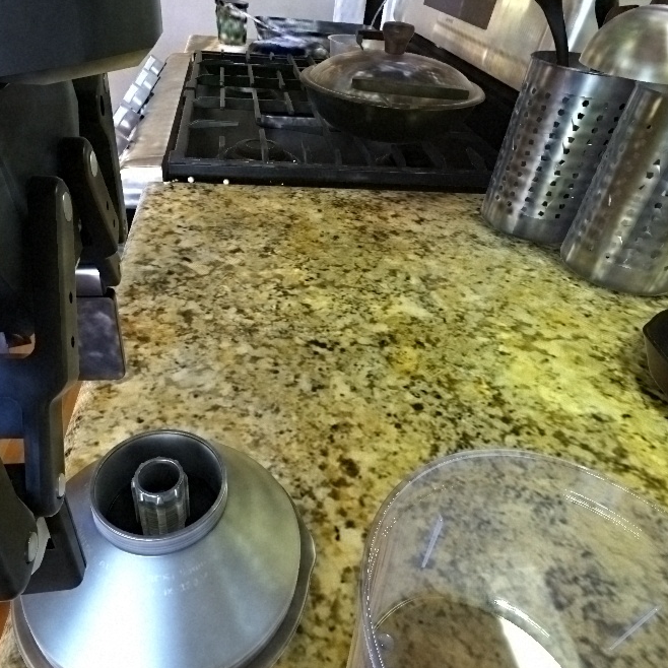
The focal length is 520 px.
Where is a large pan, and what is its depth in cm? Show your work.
Location: (390, 120)
Edge pixels: (311, 103), (465, 118)
Span in the image = √((465 − 311)² + (118 − 103)²) = 155 px
Physical span ≈ 21.9 cm
Distance from the camera = focal length × physical span / span in the image = 520 × 21.9 / 155 = 73.5 cm
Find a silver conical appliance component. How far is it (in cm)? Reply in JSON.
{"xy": [171, 540], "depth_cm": 19.6}
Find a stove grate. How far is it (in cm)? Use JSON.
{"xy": [384, 175], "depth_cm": 70.4}
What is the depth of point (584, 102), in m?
0.528
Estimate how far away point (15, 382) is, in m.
0.100
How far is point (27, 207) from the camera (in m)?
0.098
